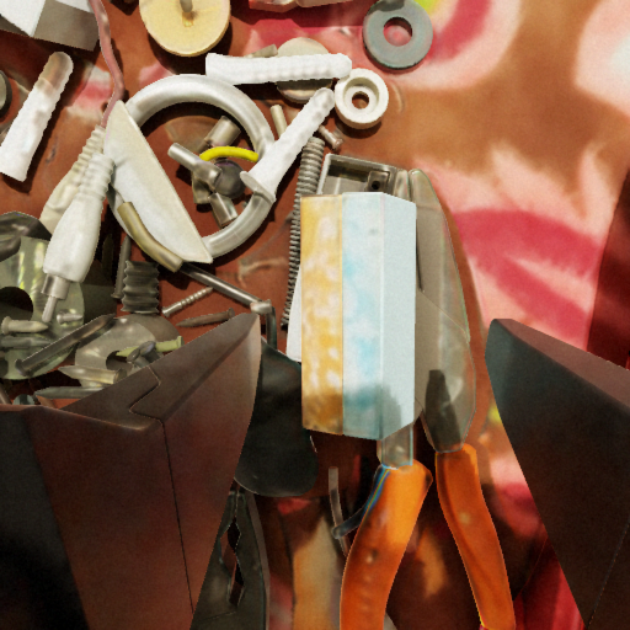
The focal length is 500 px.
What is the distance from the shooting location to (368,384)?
129mm

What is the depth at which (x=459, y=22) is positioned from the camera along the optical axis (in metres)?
0.156

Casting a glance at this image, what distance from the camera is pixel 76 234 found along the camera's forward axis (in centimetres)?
13.9

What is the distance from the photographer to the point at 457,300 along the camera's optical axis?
0.153 meters

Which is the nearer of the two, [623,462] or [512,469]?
[623,462]

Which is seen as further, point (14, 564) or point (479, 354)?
point (479, 354)

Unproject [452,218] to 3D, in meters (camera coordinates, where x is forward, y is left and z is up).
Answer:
(0.161, -0.044, 0.031)

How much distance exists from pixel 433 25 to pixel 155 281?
11.8 cm

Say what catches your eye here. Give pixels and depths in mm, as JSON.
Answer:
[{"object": "orange red handled pliers", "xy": [396, 497], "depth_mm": 156}, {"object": "white phono plug", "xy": [84, 225], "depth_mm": 140}, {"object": "wall plug", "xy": [20, 137], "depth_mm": 153}, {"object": "white semicircular plate", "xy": [164, 206], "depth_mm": 150}, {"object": "thin metal rod", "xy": [222, 286], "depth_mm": 160}, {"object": "metal fitting", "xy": [202, 175], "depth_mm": 150}]

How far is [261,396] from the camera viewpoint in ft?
0.446

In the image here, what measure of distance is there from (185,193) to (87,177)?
3.0 centimetres

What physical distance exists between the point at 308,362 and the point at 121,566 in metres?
0.087

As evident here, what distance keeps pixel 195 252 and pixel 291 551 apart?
0.347ft

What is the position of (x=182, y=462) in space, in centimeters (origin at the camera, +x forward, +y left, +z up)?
(6.8, 1.8, -2.0)

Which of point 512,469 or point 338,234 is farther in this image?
point 512,469

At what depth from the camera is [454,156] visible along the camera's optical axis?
0.524 ft

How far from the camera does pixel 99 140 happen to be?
154 mm

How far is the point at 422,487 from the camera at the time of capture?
156 millimetres
